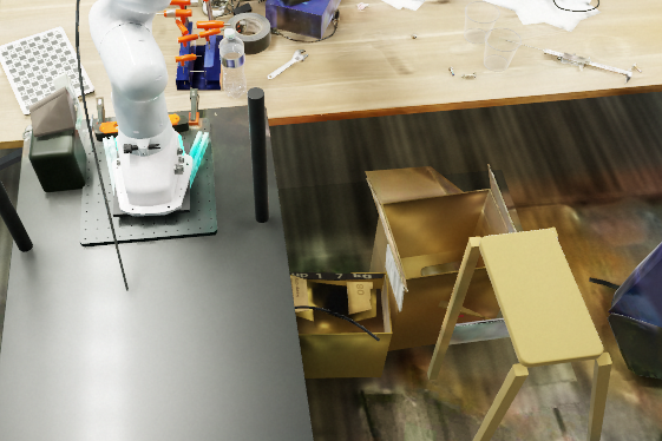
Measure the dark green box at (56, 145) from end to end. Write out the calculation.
Real size ≈ 22.5 cm
Edge pixels: (51, 93), (61, 190)
Apparent size = √((61 - 51)² + (190 - 93)²) = 98 px
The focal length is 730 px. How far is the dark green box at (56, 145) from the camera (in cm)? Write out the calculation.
Distance = focal length · real size / apparent size = 730 · 22.5 / 98 = 167.6 cm
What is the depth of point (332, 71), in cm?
205.6
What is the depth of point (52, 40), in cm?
211.5
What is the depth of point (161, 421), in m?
1.39
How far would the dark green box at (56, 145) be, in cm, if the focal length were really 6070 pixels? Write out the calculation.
Distance = focal length · real size / apparent size = 6070 · 22.5 / 98 = 1393.6 cm
